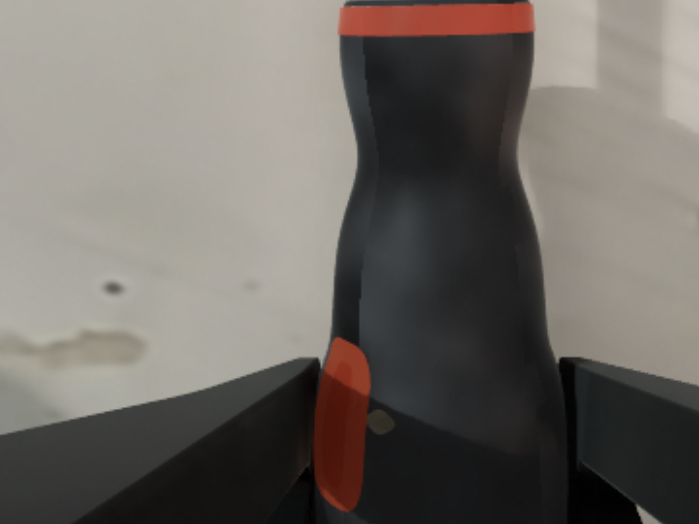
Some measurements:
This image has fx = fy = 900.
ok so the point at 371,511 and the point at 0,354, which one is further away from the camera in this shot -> the point at 0,354
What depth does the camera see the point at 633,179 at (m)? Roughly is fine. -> 0.12m
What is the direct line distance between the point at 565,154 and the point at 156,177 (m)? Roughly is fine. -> 0.05m
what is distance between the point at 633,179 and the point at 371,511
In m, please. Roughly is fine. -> 0.06m
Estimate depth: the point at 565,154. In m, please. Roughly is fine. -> 0.12m
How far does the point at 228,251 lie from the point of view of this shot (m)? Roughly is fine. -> 0.12m
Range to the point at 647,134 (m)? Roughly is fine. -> 0.12m
